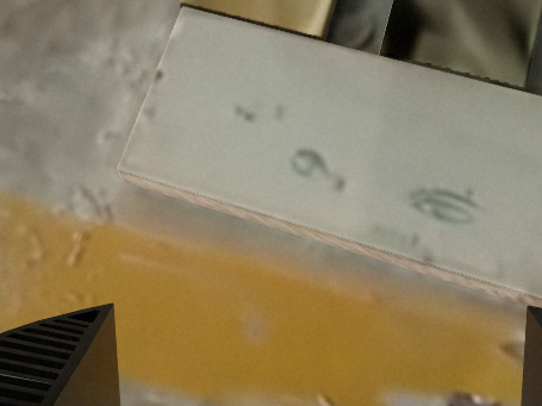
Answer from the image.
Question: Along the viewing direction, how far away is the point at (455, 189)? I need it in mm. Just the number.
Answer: 330

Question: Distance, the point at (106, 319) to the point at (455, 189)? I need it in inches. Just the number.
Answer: 7.3

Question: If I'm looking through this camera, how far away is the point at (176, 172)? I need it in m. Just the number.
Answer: 0.333

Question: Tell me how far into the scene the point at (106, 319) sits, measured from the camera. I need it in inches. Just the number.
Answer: 6.5

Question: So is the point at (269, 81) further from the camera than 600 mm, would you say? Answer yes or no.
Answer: No.

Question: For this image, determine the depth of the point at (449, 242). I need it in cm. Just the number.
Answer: 32.5

